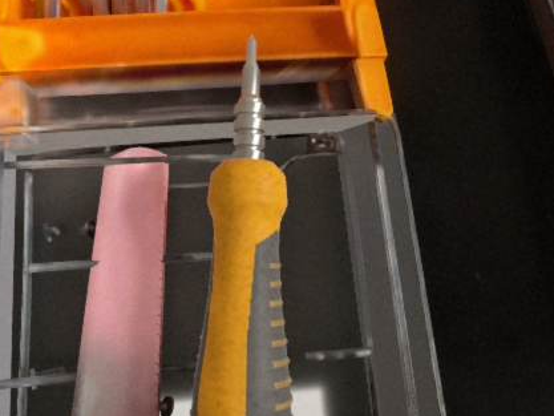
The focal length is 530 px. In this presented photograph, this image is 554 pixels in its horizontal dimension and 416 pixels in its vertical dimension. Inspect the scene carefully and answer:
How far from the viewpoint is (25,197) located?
0.12 m

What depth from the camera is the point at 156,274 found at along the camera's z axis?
113 millimetres

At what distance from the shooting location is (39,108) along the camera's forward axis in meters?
0.13

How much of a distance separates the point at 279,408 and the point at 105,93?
3.30 inches

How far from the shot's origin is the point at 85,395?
0.345 ft

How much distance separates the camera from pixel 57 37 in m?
0.12

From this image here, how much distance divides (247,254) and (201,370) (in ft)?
0.07

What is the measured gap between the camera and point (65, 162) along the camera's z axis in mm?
115

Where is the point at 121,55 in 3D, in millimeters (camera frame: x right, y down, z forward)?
(-36, -35, 117)

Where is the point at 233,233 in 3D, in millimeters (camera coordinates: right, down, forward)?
(-8, 4, 96)

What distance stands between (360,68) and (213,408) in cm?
7.9

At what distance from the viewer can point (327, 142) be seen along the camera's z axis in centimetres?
12.6

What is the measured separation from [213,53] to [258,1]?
0.02 m

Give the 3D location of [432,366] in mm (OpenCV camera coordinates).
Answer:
(30, 31, 111)

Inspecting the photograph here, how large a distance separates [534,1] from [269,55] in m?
0.07

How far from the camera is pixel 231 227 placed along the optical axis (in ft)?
0.32

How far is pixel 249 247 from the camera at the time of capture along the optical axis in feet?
0.31
